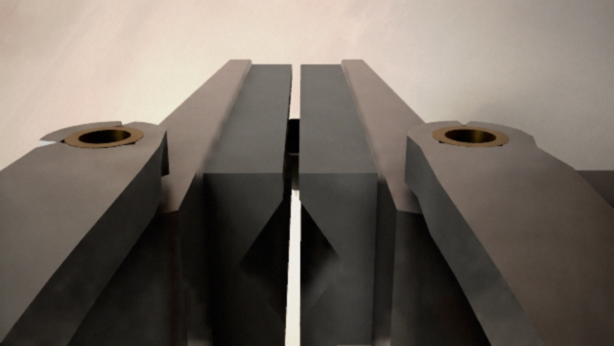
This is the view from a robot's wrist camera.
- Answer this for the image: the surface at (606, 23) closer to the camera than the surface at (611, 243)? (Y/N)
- N
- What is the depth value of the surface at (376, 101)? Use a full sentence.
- In camera coordinates, the surface at (376, 101) has a depth of 3.3 inches.
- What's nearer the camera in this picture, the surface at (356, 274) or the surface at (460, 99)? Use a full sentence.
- Out of the surface at (356, 274) and the surface at (460, 99), closest to the camera is the surface at (356, 274).
